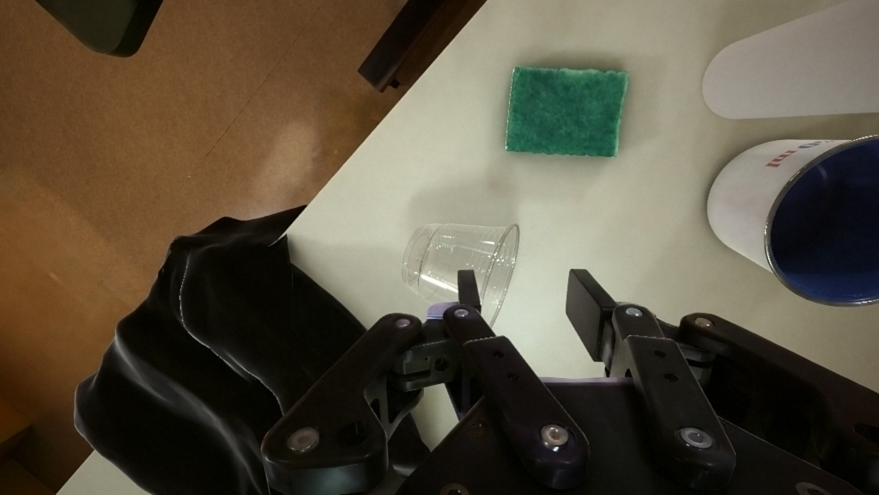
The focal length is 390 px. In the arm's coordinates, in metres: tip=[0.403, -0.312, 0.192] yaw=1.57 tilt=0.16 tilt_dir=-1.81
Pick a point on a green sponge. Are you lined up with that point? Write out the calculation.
Green sponge: at (570, 101)
Where the gripper would land: (513, 210)
Offset right in the picture ~ 0.037 m
Offset up in the picture ~ 0.086 m
Picture right, in the arm's axes = (cos(yaw), sin(yaw)) = (cos(1.57), sin(1.57)) = (0.001, 1.000)
Picture up, in the arm's axes = (-sin(yaw), cos(yaw)) = (-1.000, 0.001)
Move = offset right * picture right + offset up * picture up = 0.037 * (0.001, 1.000) + 0.086 * (-1.000, 0.001) = (-0.086, 0.037) m
Target = tip + move = (0.403, -0.312) + (-0.086, 0.037) = (0.317, -0.275) m
Length of the move = sqrt((-0.086)**2 + 0.037**2) = 0.094 m
Lined up (within 0.02 m)? 0.094 >= 0.02, so no
